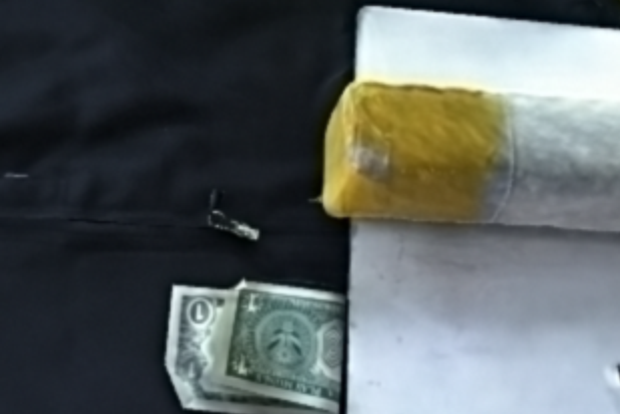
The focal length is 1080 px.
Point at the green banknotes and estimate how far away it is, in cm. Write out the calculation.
Pixel: (245, 346)
Edge pixels: (166, 339), (342, 357)
Span in the image = sqrt((342 - 166)**2 + (357 - 339)**2) = 177 px
Physical span ~ 8.7 cm
Distance from the camera = focal length * physical span / span in the image = 1080 * 8.7 / 177 = 53.1 cm
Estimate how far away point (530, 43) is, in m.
0.64
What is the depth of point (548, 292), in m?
0.56
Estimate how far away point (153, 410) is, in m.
0.52
